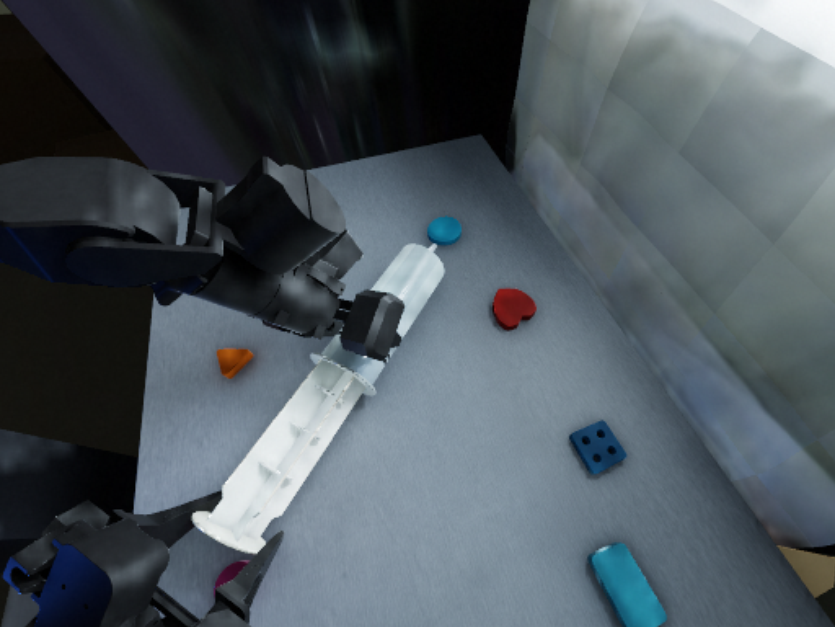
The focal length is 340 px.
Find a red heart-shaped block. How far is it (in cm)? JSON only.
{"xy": [522, 309], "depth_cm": 47.0}
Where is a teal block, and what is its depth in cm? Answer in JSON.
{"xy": [641, 611], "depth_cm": 30.7}
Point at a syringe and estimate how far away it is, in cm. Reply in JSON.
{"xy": [302, 425], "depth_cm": 35.4}
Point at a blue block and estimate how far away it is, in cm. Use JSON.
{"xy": [612, 441], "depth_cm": 38.4}
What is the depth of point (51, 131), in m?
1.30
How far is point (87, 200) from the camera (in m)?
0.19
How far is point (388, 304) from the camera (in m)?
0.30
